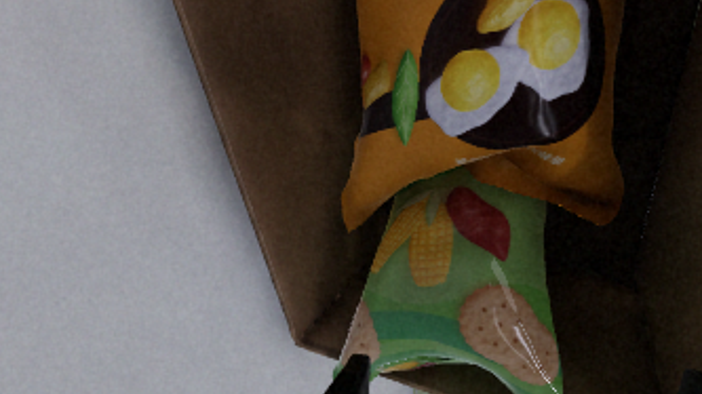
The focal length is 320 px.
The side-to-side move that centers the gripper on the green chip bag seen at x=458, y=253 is twelve millimetres left.
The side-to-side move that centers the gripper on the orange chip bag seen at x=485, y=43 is seven millimetres left.
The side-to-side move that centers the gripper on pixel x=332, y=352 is eighty-one millimetres left.
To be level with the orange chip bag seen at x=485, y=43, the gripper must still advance thirty-seven millimetres.
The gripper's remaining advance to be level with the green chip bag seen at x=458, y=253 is forty-nine millimetres.
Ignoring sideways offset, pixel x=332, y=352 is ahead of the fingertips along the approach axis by eighty-six millimetres.
